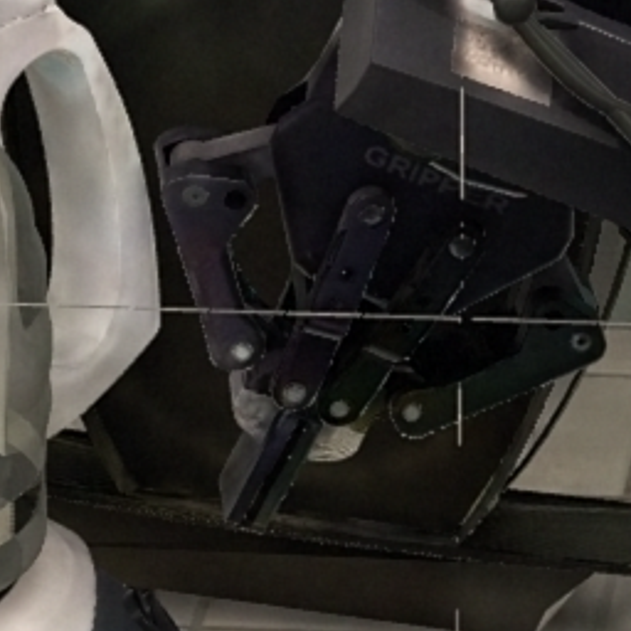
Distance of point (407, 590) from the lens? Use feet. Reply in plain English.
Answer: Around 5.8 feet.
distance point (407, 590) and point (109, 213)
Use feet. Reply in plain English.
Answer: Estimated: 0.5 feet.
What depth would a depth sensor at the camera report for point (398, 405)? Use feet. Reply in plain English.
Answer: About 5.4 feet.
Estimate the distance that separates point (398, 405) and point (511, 501). Use feet. Reply in plain English.
Answer: About 0.5 feet.
Depth to point (511, 501), please. Use feet. Reply in plain English.
Answer: Its depth is about 5.9 feet.
